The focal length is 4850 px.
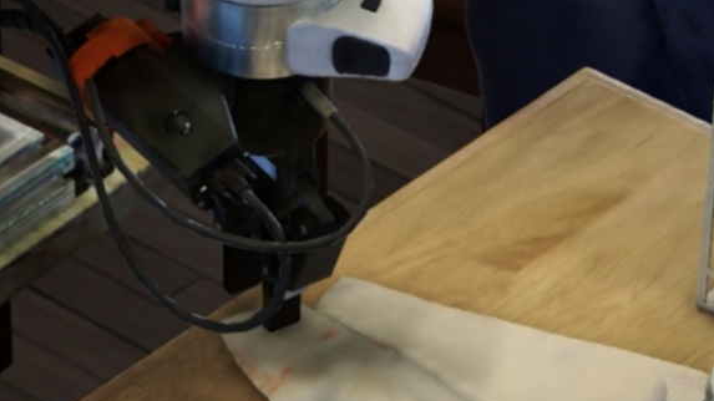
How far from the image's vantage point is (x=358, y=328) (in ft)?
8.78

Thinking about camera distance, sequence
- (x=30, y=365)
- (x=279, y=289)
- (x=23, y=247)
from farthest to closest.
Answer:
(x=30, y=365)
(x=23, y=247)
(x=279, y=289)

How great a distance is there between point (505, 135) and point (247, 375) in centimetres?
28.4

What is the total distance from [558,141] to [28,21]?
39.3 centimetres

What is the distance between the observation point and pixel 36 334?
164.75 inches

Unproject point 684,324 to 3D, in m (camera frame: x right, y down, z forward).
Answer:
(0.182, 0.069, 2.691)

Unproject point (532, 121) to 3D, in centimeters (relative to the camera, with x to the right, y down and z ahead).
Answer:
(10.3, -4.7, 285.3)

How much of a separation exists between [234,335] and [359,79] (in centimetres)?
185.4

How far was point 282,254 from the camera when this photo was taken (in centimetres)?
246.7

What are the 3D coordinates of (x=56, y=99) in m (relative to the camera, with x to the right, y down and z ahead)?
(-0.178, -0.060, 2.878)

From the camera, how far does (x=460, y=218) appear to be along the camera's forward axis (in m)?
2.77

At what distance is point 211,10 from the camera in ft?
8.31

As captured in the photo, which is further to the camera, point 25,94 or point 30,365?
point 30,365

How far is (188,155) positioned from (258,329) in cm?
20.2

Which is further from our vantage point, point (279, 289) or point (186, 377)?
point (186, 377)

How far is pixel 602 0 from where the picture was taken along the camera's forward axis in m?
3.30

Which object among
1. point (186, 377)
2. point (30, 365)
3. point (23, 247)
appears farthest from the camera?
point (30, 365)

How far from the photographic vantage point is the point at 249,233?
8.800ft

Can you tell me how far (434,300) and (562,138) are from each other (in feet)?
0.59

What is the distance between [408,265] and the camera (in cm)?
273.3

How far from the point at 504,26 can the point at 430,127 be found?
1.07m

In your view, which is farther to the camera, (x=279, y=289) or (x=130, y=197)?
(x=130, y=197)

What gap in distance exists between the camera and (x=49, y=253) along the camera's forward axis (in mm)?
2839
